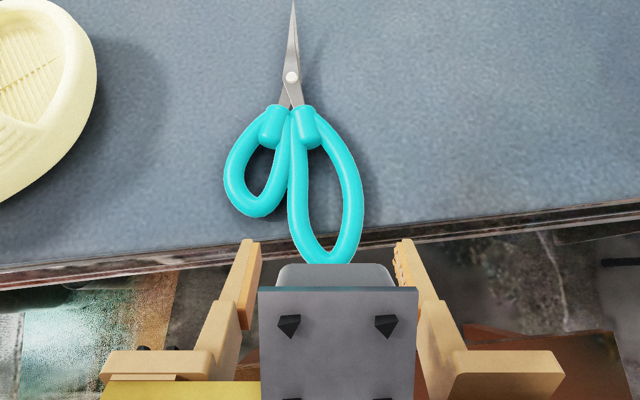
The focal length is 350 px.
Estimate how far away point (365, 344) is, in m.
0.06
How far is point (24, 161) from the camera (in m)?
0.18
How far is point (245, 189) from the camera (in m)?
0.19
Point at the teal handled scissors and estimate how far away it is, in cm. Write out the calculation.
Pixel: (290, 167)
Edges: (224, 168), (331, 127)
Size in the image = sqrt((331 - 224)^2 + (168 - 127)^2) = 115 px
Physical size: about 6.4 cm
Distance = focal length * physical size / size in the image = 350 * 6.4 / 115 = 19.5 cm
